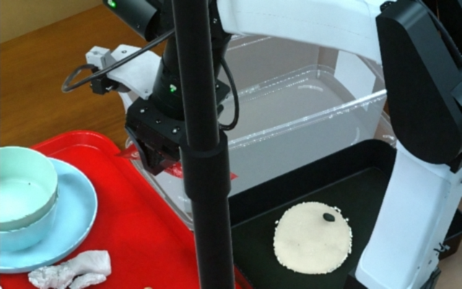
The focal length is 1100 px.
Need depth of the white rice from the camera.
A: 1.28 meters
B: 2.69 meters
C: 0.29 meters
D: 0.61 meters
A
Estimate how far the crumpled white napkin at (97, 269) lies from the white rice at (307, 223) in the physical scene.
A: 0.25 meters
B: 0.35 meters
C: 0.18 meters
A
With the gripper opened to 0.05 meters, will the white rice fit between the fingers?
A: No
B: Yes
A
